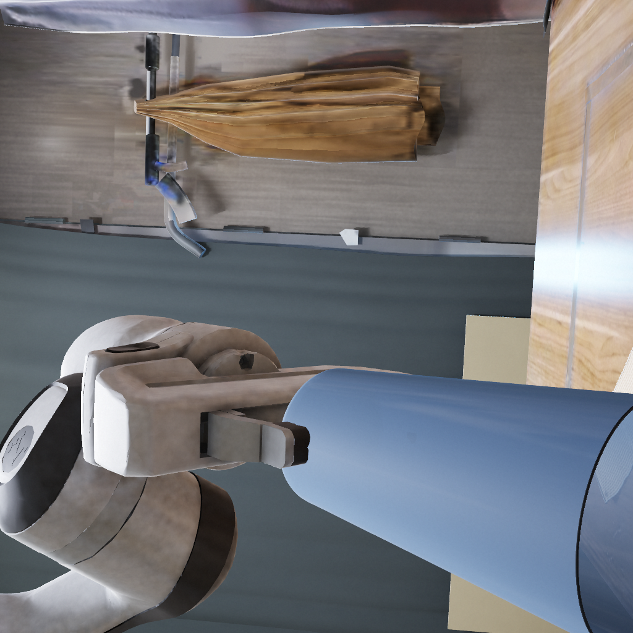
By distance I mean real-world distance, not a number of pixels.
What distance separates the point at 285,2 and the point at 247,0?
0.198 feet

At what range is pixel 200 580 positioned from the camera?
516 millimetres

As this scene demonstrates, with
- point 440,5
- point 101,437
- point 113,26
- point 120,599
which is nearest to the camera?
point 101,437

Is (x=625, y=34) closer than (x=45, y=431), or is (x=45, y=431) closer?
(x=45, y=431)

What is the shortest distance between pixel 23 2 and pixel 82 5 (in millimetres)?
101

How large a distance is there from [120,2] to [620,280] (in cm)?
96.2

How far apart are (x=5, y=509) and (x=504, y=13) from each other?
110.2cm

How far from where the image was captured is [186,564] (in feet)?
1.669

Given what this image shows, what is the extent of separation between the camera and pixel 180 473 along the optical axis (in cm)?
52.9

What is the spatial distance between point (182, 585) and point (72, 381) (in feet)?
0.517

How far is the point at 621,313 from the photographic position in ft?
2.139

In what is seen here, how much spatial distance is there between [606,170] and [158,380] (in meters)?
0.507

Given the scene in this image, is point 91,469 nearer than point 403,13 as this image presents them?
Yes

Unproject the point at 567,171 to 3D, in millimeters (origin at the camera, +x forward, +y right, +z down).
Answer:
(867, 290, -168)

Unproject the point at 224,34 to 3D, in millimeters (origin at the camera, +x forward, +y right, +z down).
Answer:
(1296, -160, -486)

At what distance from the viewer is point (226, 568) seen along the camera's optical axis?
1.752ft

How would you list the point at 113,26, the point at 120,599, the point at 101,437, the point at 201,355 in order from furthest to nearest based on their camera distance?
the point at 113,26 → the point at 120,599 → the point at 201,355 → the point at 101,437

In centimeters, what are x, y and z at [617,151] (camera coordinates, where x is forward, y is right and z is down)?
(68.6, 27.6, -15.1)

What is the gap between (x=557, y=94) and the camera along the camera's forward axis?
36.92 inches

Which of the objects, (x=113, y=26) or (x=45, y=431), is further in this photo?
(x=113, y=26)

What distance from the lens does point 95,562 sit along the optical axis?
0.482 meters

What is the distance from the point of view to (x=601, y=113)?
744 mm

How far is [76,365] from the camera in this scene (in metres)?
0.532
